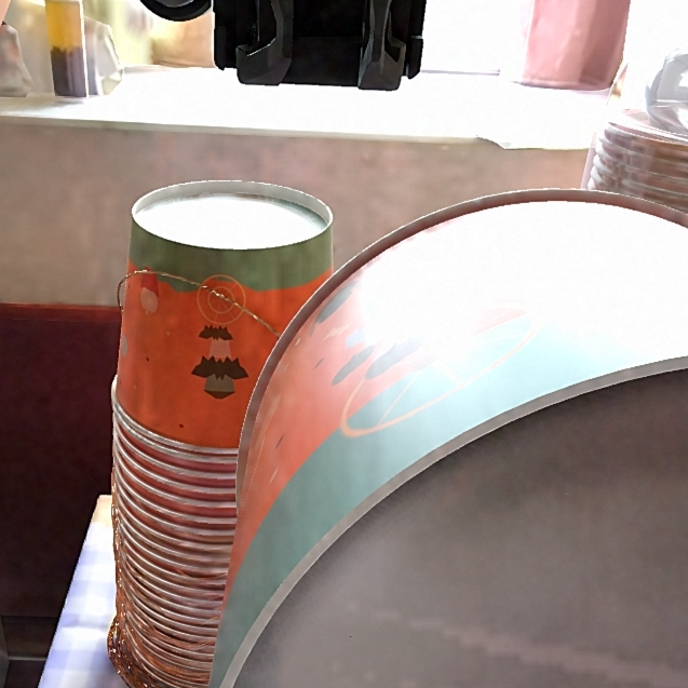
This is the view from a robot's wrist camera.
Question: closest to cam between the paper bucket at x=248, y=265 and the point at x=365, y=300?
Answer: The point at x=365, y=300

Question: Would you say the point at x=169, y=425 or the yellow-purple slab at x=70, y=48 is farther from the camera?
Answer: The yellow-purple slab at x=70, y=48

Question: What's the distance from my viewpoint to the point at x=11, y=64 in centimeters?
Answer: 123.6 cm

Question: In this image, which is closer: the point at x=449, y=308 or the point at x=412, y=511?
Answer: The point at x=412, y=511

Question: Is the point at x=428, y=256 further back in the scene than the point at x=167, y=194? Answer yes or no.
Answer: No

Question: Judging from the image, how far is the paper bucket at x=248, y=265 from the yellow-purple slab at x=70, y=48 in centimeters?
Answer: 90.4 cm

